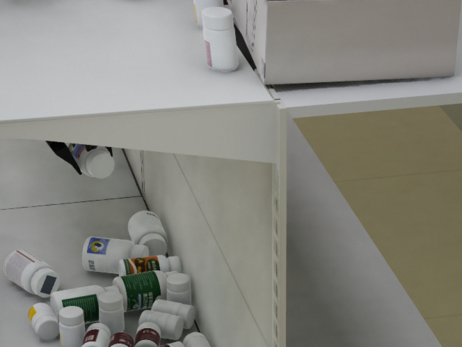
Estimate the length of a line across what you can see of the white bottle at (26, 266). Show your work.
Actual span ~ 4.7 cm
Edge pixels: (16, 283), (34, 255)
Apparent span = sqrt((34 - 16)**2 + (283 - 255)**2) = 33 px
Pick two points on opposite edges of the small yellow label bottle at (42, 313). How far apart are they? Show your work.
Actual span ~ 3.3 cm
Edge pixels: (29, 320), (51, 309)
Apparent span = sqrt((51 - 29)**2 + (320 - 309)**2) = 25 px
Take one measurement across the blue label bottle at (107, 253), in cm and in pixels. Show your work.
Actual span ~ 4.9 cm
Edge pixels: (105, 272), (109, 238)
Apparent span = sqrt((109 - 105)**2 + (272 - 238)**2) = 34 px
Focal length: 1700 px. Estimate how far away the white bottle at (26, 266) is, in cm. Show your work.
Depth = focal length * actual span / apparent span = 1700 * 4.7 / 33 = 242.1 cm
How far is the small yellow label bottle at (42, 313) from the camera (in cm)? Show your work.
Depth = focal length * actual span / apparent span = 1700 * 3.3 / 25 = 224.4 cm
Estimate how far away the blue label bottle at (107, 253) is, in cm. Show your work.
Depth = focal length * actual span / apparent span = 1700 * 4.9 / 34 = 245.0 cm
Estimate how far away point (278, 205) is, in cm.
173.7
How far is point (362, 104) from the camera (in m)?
1.717
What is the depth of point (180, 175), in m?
2.324
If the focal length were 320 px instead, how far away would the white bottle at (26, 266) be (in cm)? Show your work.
Depth = focal length * actual span / apparent span = 320 * 4.7 / 33 = 45.6 cm
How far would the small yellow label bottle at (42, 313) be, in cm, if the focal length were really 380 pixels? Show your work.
Depth = focal length * actual span / apparent span = 380 * 3.3 / 25 = 50.2 cm
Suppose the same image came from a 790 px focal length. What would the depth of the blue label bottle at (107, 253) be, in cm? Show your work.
Depth = focal length * actual span / apparent span = 790 * 4.9 / 34 = 113.9 cm
